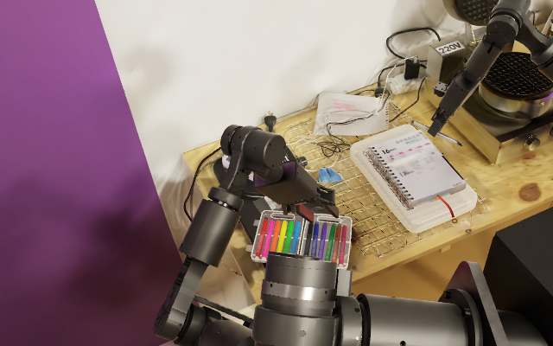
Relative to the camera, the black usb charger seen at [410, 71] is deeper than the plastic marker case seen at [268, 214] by 0.3 metres.
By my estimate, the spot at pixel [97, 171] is 1.6 metres from the camera.
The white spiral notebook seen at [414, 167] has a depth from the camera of 1.5 metres.
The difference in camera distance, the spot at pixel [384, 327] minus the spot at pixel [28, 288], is -1.1 metres.
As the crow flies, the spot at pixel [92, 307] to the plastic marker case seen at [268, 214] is 0.8 metres.
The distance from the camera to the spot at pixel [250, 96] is 1.7 metres.
